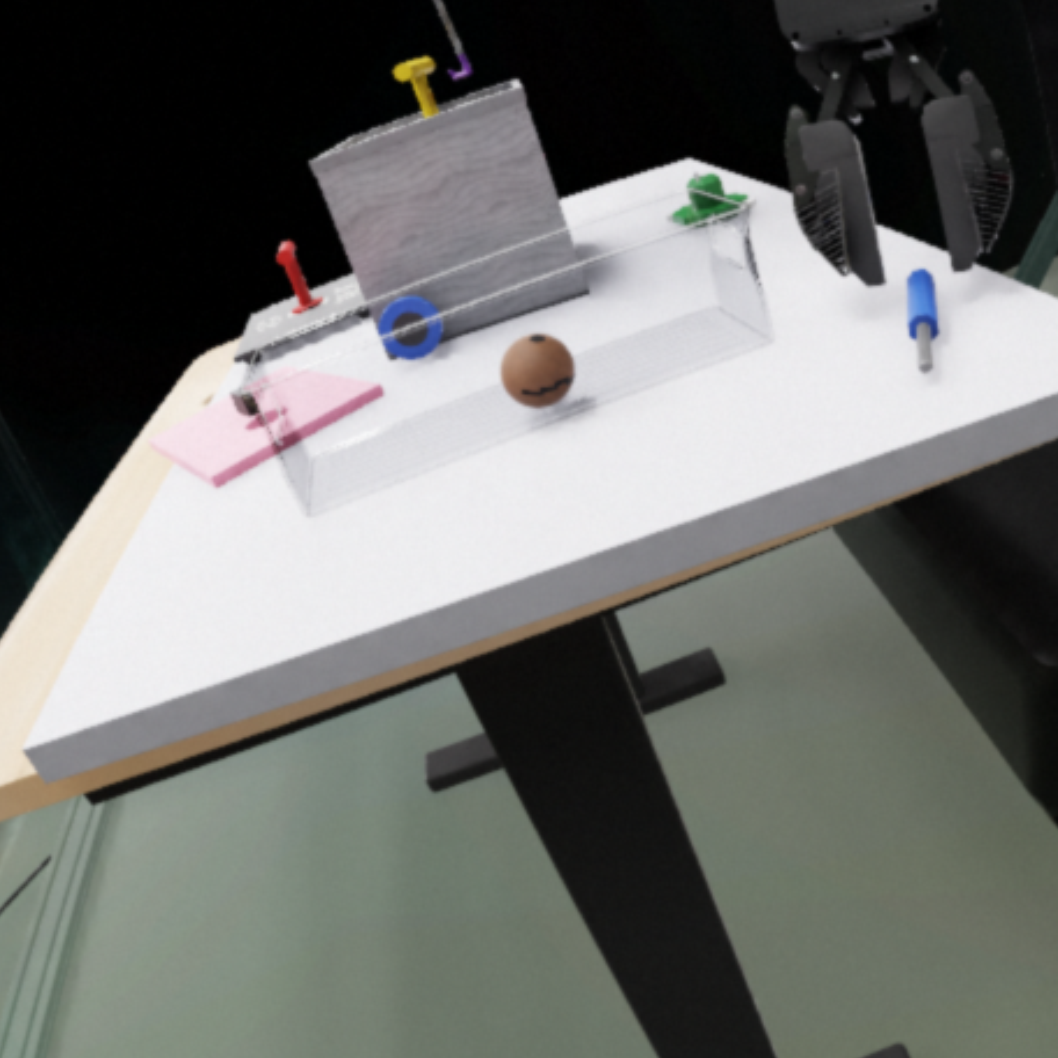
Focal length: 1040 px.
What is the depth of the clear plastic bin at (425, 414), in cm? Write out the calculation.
Real span ≈ 24.3 cm
Edge pixels: (268, 436), (753, 253)
Span in the image = √((753 - 268)² + (436 - 253)²) = 518 px
Distance from the camera = focal length · real span / span in the image = 1040 · 24.3 / 518 = 48.8 cm
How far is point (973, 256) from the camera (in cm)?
46.6
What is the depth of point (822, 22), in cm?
44.5
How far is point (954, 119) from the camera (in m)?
0.445
